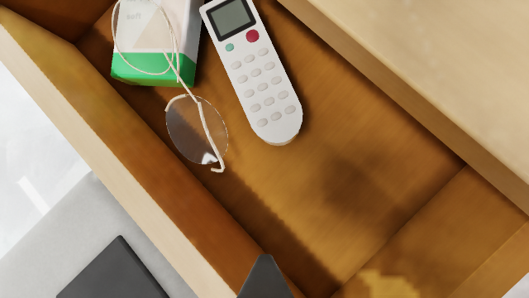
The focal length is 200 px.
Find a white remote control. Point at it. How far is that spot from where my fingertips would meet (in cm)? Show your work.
Where the fingertips would meet: pixel (265, 267), depth ≈ 7.5 cm
White remote control: pixel (245, 60), depth ≈ 14.9 cm
Ahead = object depth − fingertip depth = 14.9 − 7.5 = 7.4 cm
Right of the fingertips ≈ -1.4 cm
Down from the fingertips ≈ -10.9 cm
Straight-line distance = √(ahead² + right² + down²) = √(7.4² + (-1.4)² + (-10.9)²) = 13.2 cm
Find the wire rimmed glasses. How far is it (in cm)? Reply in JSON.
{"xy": [140, 49], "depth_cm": 15.3}
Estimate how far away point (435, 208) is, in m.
0.142
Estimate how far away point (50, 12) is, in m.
0.166
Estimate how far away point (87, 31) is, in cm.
19.4
